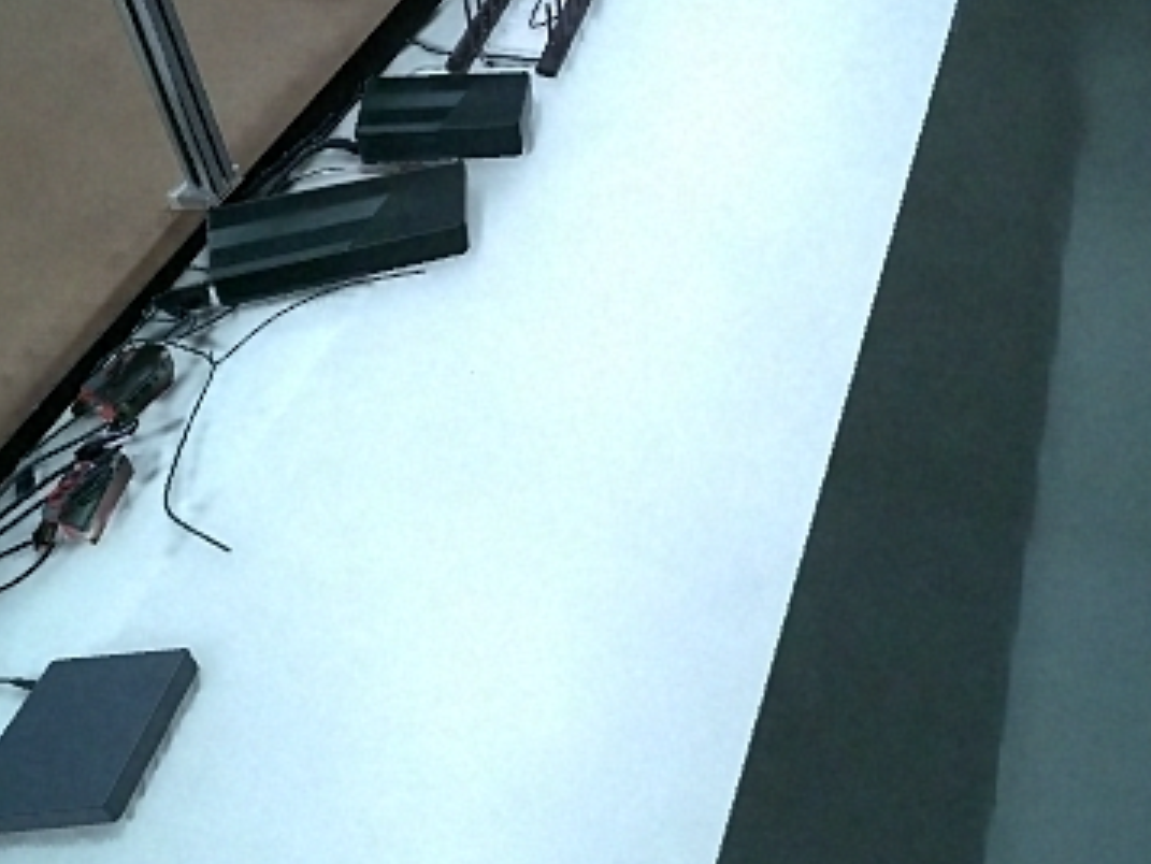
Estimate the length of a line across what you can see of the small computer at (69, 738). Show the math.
Real size ≈ 11.8 cm
Edge pixels: (21, 706), (138, 785)
Size in pixels = √((138 - 21)² + (785 - 706)²) = 141 px
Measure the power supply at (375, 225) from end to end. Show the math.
Real size ≈ 28.7 cm
Edge pixels: (209, 259), (469, 207)
Size in pixels = √((469 - 209)² + (259 - 207)²) = 265 px
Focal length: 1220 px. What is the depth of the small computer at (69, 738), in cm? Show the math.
Distance from the camera = focal length × real size / size in pixels = 1220 × 11.8 / 141 = 102.1 cm
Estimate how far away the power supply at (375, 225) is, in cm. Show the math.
Distance from the camera = focal length × real size / size in pixels = 1220 × 28.7 / 265 = 132.1 cm
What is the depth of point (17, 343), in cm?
128.5
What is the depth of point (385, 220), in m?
1.38
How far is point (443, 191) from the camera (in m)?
1.41
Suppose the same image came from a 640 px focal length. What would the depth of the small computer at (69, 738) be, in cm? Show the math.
Distance from the camera = focal length × real size / size in pixels = 640 × 11.8 / 141 = 53.6 cm
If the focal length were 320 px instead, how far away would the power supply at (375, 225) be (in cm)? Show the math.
Distance from the camera = focal length × real size / size in pixels = 320 × 28.7 / 265 = 34.7 cm
